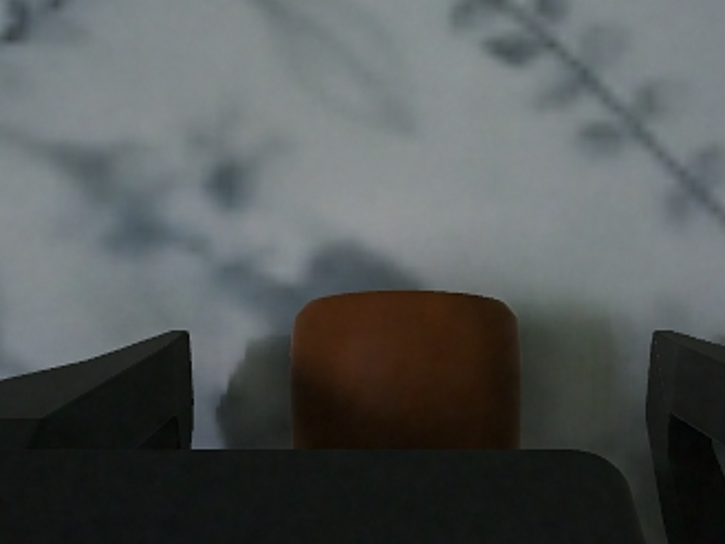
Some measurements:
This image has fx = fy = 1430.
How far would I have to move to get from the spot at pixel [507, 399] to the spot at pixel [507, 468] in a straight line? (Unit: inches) About 2.7in.
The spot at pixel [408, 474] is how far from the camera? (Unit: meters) About 0.120m.
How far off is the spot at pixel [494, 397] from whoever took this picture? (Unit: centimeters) About 18.5cm.
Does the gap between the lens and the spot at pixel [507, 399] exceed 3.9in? Yes.
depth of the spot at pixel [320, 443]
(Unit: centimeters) About 18.5cm.
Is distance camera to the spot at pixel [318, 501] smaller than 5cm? No.
